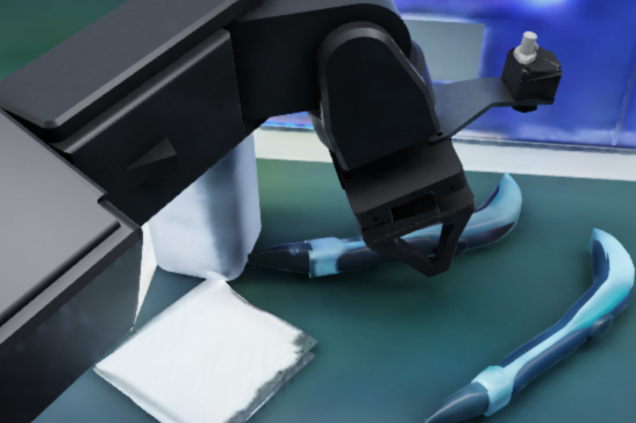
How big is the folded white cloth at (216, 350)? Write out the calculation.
Physical size ≈ 9.7 cm
Opposite edges: (150, 414), (260, 309)
Apparent size = sqrt((260 - 150)^2 + (414 - 309)^2) = 152 px
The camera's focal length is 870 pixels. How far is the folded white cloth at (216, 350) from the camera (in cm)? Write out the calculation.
Depth = focal length * physical size / apparent size = 870 * 9.7 / 152 = 55.5 cm
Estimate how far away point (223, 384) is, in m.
0.514
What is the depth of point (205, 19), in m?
0.387
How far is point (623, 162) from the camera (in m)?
0.662
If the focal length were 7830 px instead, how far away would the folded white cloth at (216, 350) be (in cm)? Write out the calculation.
Depth = focal length * physical size / apparent size = 7830 * 9.7 / 152 = 499.7 cm
